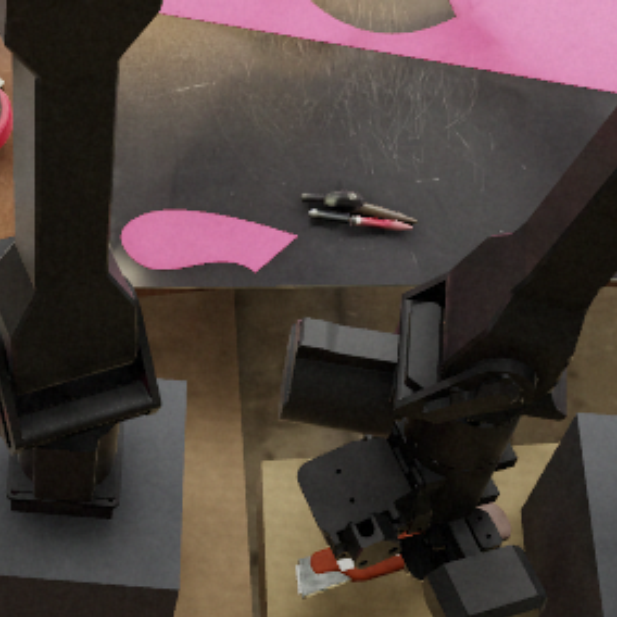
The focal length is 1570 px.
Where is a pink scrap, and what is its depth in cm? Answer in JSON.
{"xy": [194, 229], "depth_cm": 104.3}
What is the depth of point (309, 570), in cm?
100.0
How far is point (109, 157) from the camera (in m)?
0.72
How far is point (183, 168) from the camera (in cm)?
106.7
